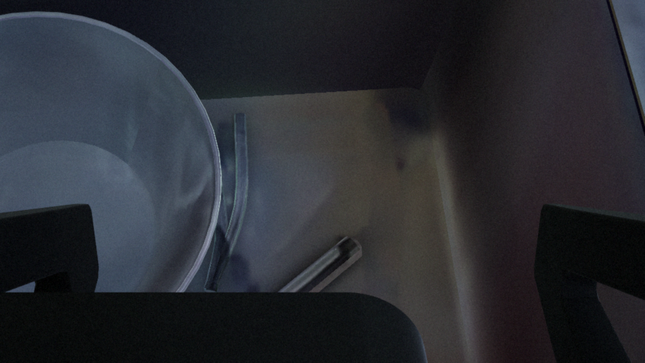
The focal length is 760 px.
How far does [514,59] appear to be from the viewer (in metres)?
0.467

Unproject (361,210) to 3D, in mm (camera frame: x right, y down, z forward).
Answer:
(32, 24, 618)

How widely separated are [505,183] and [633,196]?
5.95 inches

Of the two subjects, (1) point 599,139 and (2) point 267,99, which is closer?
(1) point 599,139

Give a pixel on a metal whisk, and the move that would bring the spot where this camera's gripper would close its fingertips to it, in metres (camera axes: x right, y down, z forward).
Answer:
(331, 271), offset (0.008, 0.058, 0.440)

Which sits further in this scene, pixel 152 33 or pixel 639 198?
pixel 152 33

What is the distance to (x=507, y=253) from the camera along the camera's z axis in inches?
19.54

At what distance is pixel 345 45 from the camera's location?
23.41 inches

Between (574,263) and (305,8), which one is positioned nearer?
(574,263)

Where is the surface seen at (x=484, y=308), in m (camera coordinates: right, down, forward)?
(0.116, 0.091, 0.545)

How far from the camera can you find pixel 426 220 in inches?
24.34

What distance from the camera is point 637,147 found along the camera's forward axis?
13.32 inches

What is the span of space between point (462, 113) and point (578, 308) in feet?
1.507

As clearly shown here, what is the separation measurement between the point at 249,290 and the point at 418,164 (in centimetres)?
17.6

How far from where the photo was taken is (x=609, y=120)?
361 millimetres

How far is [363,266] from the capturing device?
60.0 cm

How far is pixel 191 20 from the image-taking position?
0.545 meters

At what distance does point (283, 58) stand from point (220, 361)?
1.856 ft
